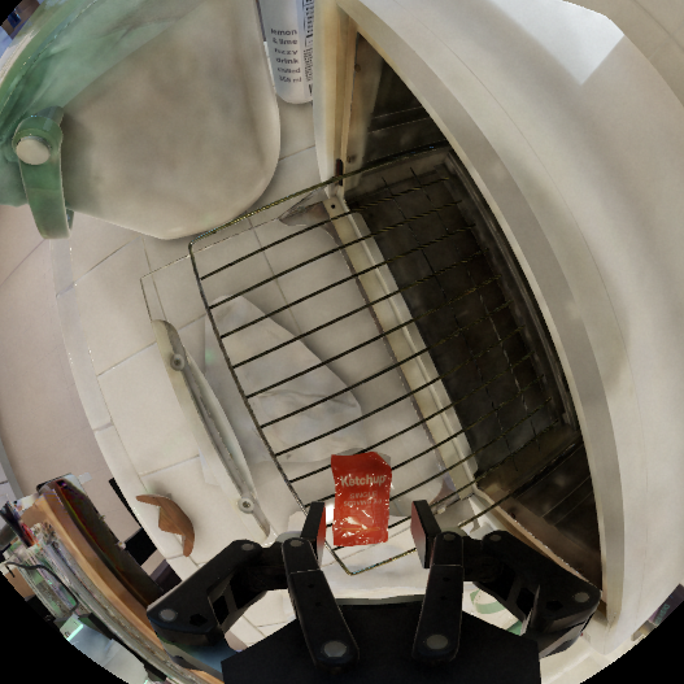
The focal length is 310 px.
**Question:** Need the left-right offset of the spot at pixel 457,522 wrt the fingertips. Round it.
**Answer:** Right 9 cm

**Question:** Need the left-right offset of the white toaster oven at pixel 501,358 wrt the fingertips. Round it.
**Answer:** Right 12 cm

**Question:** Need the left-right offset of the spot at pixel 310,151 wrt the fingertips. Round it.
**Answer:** Left 5 cm

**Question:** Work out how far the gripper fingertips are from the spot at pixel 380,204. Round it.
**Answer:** About 23 cm

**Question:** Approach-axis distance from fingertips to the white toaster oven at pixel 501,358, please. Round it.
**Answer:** About 9 cm

